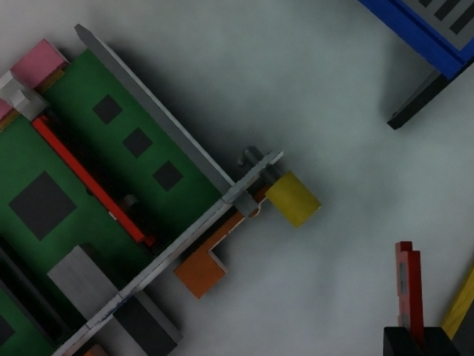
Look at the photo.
(1) From this vantage point, how far off is the pink t-shaped bar at 33,61?
1. 260mm 2. 383mm
Solution: 1.
(2) up or down in the picture so the gripper points at the pink t-shaped bar at 33,61
1. up 2. down
Solution: 1.
(3) Which way should the end effector shift to line up with the pink t-shaped bar at 33,61, left or right?
1. left 2. right
Solution: 1.
